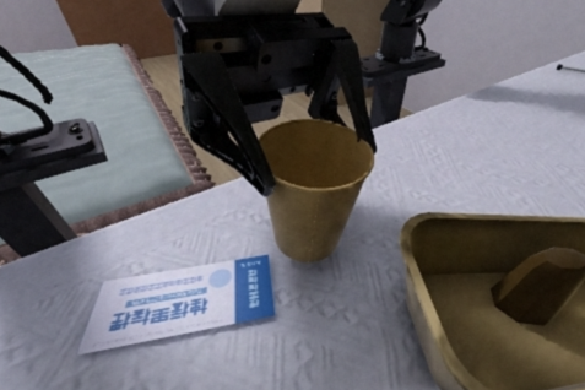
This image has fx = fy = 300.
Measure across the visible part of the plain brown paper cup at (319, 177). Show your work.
Real span ~ 9.7 cm
Edges: (312, 119), (330, 254)
Span in the image = sqrt((330 - 312)**2 + (254 - 119)**2) = 136 px
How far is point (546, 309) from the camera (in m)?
0.19
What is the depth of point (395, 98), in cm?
59.4
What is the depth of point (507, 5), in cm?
144.0
